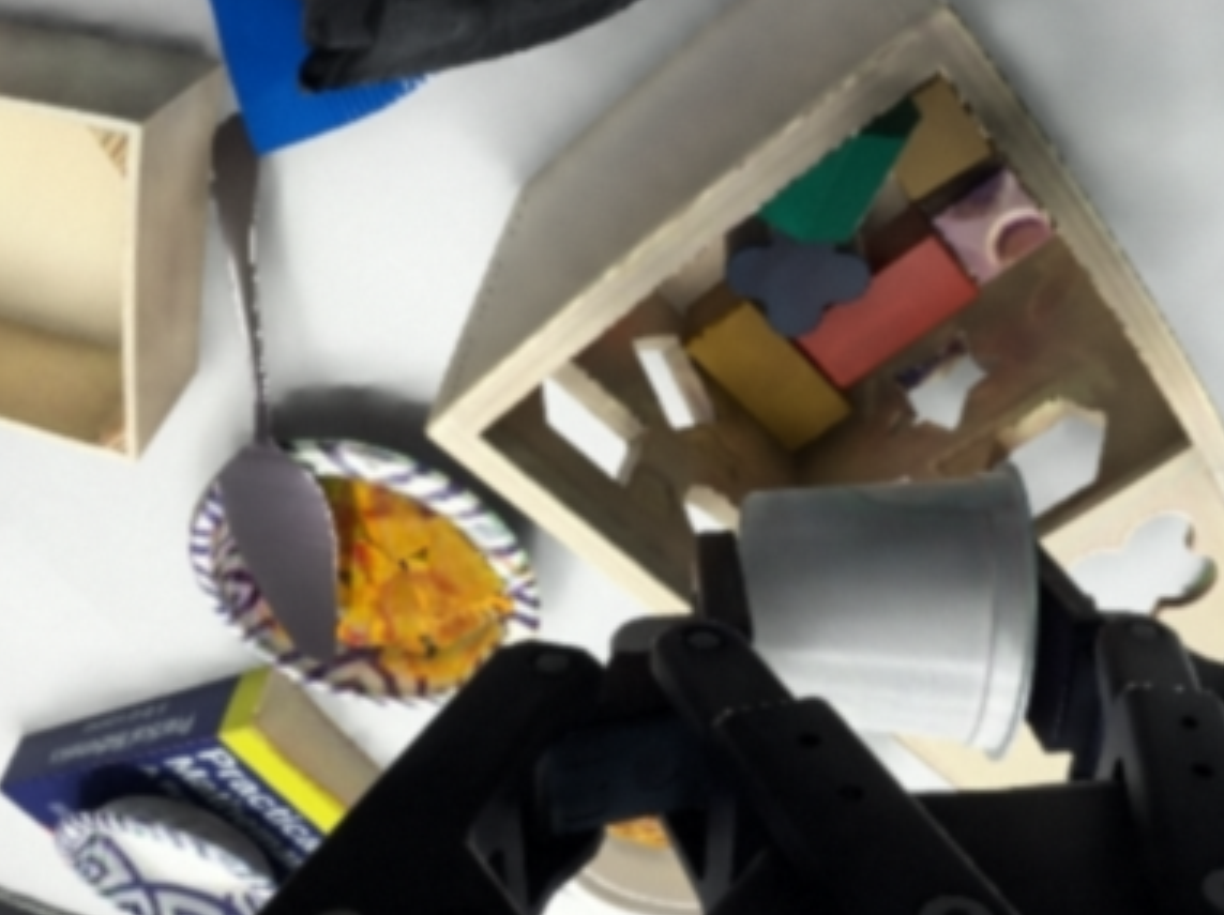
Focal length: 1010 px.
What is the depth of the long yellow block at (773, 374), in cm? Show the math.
Real size ≈ 6.3 cm
Opposite edges: (697, 298), (828, 429)
Apparent size = √((828 - 697)² + (429 - 298)²) = 185 px
Distance from the camera = focal length × real size / apparent size = 1010 × 6.3 / 185 = 34.4 cm
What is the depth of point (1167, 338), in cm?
19.3
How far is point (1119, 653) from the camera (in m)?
0.118
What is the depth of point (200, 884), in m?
0.555
